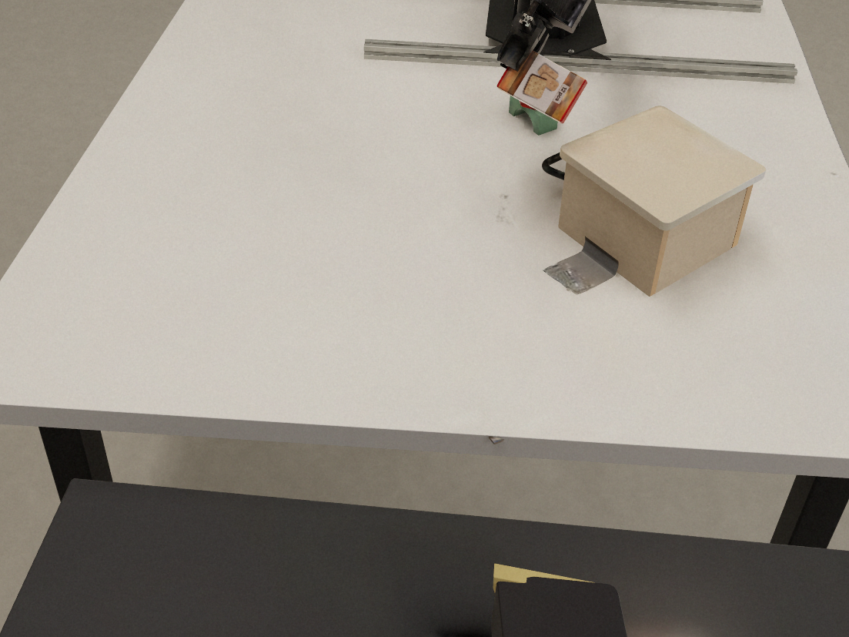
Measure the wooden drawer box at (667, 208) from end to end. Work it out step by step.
Actual size ≈ 21.3 cm
Endpoints: (562, 145), (732, 247)
Apparent size = √((732 - 562)² + (247 - 145)²) = 198 px
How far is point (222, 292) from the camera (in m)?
0.967
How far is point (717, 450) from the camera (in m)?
0.845
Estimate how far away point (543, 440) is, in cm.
84.5
